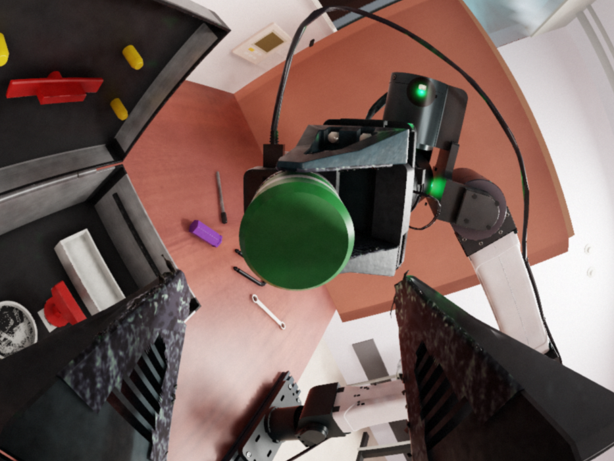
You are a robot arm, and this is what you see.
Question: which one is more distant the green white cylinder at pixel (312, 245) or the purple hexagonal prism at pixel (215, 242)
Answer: the purple hexagonal prism

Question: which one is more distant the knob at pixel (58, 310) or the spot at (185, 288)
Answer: the knob at pixel (58, 310)

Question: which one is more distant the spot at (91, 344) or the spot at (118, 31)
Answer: the spot at (118, 31)

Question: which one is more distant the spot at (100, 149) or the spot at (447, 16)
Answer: the spot at (447, 16)

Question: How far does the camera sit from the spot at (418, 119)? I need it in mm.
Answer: approx. 238mm

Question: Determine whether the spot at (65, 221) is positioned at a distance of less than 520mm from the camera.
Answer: yep

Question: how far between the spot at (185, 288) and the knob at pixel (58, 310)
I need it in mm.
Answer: approx. 215mm

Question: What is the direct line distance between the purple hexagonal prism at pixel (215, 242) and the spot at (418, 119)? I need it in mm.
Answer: approx. 440mm

